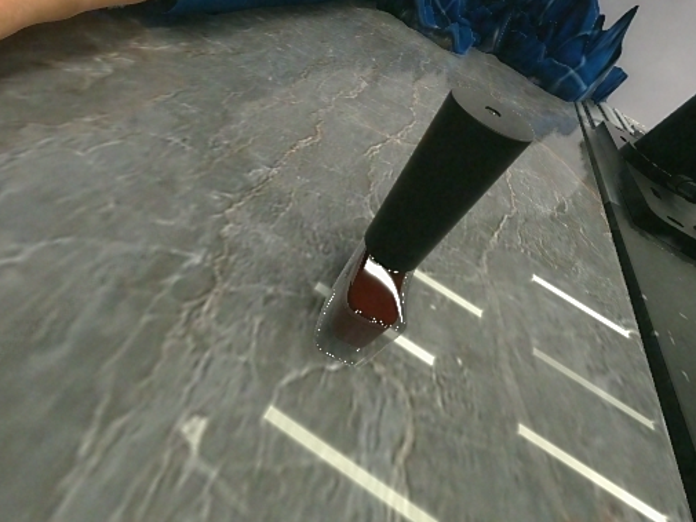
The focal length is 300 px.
Seen from the camera, the black nail polish cap seen at (447, 171) lies at a depth of 0.048 metres.
From the viewpoint of this photo, the blue plaid shirt seen at (558, 36) is 0.355 metres away.
The spot at pixel (510, 174) is at a depth of 0.186 metres.
